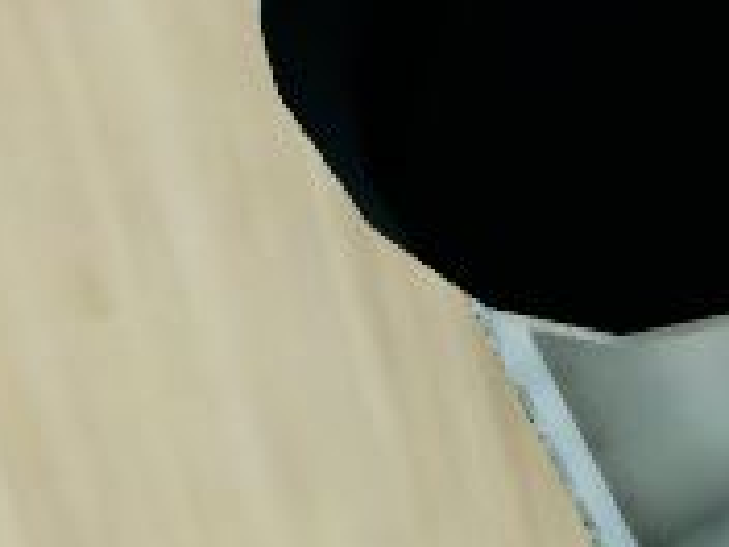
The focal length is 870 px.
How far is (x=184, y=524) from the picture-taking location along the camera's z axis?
0.196 metres

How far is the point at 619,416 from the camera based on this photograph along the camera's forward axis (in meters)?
0.179

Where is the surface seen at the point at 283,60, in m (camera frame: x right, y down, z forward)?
(-0.001, -0.004, 0.018)

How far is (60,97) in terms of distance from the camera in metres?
0.183

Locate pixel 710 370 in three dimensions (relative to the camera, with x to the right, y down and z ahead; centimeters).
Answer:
(7.3, 2.1, 17.5)

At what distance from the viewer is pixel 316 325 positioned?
185mm

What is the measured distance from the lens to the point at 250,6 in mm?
176

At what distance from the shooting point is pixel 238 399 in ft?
0.623

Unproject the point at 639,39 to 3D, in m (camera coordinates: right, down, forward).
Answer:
(0.007, -0.006, 0.022)

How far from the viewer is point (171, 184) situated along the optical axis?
0.603 ft

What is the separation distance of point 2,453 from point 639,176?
19.3 centimetres

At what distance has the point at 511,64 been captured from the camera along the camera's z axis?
0.023 m

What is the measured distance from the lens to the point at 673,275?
2.1 cm
